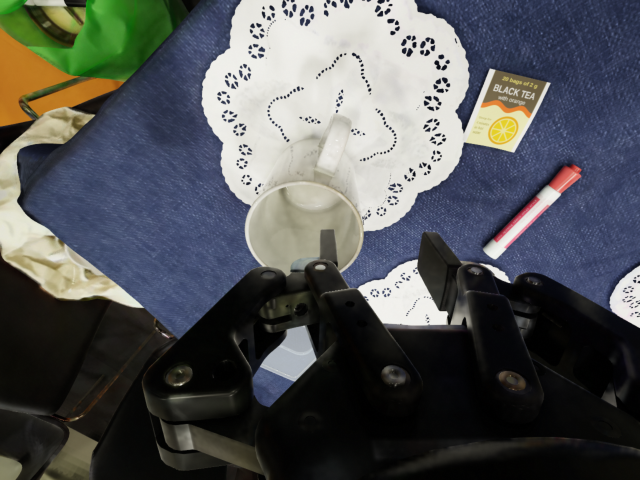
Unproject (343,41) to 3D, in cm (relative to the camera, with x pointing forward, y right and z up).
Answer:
(28.8, 2.0, 17.0)

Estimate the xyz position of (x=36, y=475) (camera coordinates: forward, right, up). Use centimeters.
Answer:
(105.6, -89.4, -74.3)

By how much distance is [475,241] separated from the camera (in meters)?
0.392

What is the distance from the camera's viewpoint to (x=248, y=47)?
295 mm

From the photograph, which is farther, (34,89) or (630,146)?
(34,89)

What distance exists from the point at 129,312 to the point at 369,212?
5.017ft

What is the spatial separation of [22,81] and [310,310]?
1.373 metres

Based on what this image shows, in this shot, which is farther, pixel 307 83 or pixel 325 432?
pixel 307 83

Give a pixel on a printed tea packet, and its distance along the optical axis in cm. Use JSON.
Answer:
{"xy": [523, 97], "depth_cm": 30.3}

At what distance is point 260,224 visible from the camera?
283mm

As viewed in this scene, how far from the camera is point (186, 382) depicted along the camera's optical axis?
7.5 cm

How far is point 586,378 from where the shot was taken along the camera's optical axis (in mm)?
104

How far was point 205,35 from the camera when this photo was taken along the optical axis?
0.294 metres

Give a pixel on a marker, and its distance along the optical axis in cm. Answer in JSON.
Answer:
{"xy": [547, 200], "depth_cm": 34.1}

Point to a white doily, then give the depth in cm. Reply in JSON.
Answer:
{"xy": [335, 36], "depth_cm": 28.6}

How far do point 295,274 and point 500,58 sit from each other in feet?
0.939

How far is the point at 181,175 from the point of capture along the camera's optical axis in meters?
0.368

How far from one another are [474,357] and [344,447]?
0.040 metres

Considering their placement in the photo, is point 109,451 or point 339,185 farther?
point 109,451

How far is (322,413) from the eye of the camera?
0.235ft
